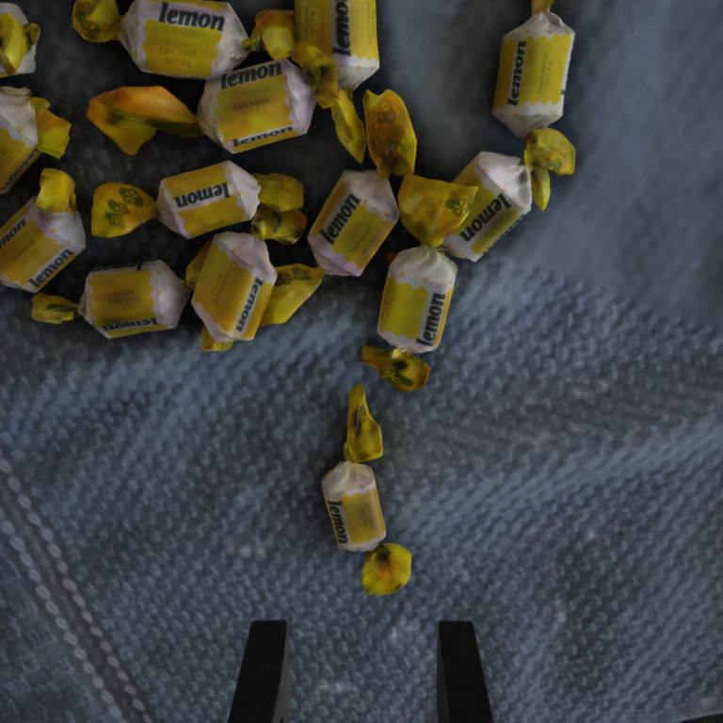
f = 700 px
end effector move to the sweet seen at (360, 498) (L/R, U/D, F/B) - Left: 0.001 metres / up: 0.015 metres / forward: 0.039 metres
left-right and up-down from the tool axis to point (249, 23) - Left: 0.025 metres / up: 0.126 metres
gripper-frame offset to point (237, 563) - Left: 0.035 metres / down: 0.012 metres / forward: 0.052 metres
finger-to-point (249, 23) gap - 0.138 metres
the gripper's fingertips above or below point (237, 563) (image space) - Below
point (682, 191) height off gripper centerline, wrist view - Up: 0.089 metres
